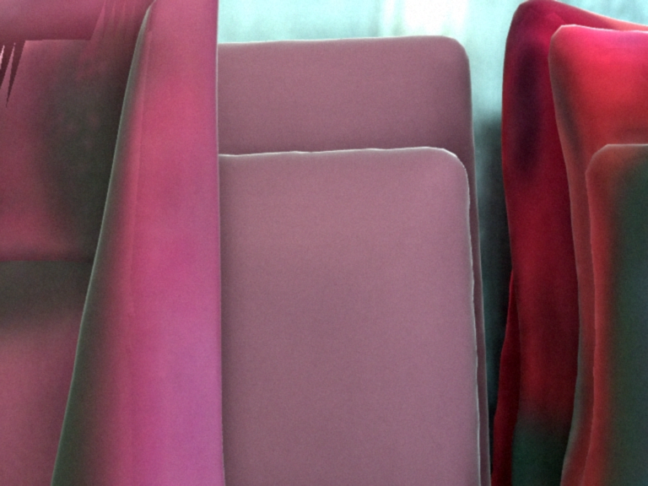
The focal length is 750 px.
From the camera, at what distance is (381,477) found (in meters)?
0.15

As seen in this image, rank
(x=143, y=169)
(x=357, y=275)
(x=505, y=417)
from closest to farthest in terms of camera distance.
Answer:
1. (x=143, y=169)
2. (x=357, y=275)
3. (x=505, y=417)

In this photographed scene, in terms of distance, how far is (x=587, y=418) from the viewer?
6.52 inches

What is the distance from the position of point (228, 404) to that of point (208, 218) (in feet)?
0.14

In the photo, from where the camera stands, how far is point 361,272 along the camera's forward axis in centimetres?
14.9

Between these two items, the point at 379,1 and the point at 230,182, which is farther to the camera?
the point at 379,1

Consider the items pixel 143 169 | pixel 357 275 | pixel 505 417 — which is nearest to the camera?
pixel 143 169

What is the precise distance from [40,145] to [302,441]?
0.257 ft

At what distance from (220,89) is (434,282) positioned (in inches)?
2.88

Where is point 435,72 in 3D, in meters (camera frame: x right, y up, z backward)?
(0.027, 0.041, -0.183)

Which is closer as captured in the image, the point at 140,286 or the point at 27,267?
the point at 140,286

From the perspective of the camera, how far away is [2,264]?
15.6 centimetres

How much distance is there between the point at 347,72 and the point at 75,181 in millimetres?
72

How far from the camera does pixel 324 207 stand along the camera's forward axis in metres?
0.15

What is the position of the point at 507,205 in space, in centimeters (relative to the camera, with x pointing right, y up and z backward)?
(4.8, 1.0, -19.5)

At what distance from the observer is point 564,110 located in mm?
154

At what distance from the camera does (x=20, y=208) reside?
151 millimetres

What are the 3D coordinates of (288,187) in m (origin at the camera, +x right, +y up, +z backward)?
(-0.007, 0.011, -0.154)

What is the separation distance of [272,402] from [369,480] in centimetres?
2.6

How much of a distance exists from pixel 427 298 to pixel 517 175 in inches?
2.10

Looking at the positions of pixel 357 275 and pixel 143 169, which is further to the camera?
pixel 357 275

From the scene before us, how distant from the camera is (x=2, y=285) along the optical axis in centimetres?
15.7

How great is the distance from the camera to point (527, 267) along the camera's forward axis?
0.19 m
